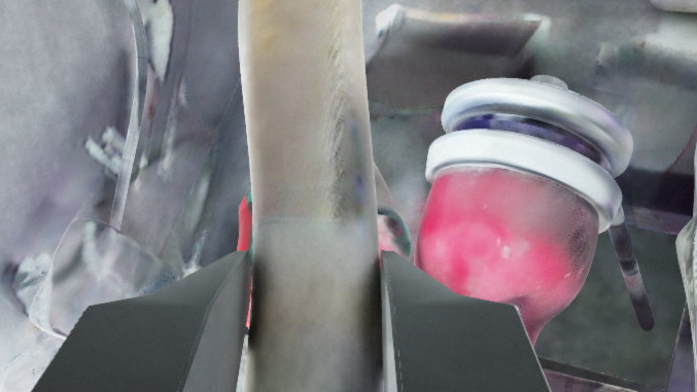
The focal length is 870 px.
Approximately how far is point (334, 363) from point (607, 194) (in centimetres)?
14.5

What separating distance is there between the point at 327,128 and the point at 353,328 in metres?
0.031

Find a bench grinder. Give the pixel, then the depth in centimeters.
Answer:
[598, 182], 22.7 centimeters

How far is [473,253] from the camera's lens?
0.222 m

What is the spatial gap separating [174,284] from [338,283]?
0.075ft

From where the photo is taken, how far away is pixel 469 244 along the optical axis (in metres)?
0.223

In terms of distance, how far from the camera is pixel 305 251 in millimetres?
114

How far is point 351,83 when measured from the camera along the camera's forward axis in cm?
13.0

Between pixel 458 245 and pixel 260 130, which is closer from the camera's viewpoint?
pixel 260 130

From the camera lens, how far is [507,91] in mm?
232

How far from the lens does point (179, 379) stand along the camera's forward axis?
0.073 meters

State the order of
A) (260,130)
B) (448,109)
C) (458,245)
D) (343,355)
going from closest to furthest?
(343,355) → (260,130) → (458,245) → (448,109)

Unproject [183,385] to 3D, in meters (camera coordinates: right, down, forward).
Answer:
(-0.013, 0.015, 0.072)

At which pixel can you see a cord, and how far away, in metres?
(131, 145), 0.303 metres

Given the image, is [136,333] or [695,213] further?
[695,213]

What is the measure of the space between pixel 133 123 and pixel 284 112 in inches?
7.40

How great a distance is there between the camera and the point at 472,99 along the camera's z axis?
23.9 cm

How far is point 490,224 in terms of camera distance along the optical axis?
222mm

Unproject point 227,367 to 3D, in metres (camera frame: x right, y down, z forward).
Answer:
(-0.013, 0.019, 0.097)
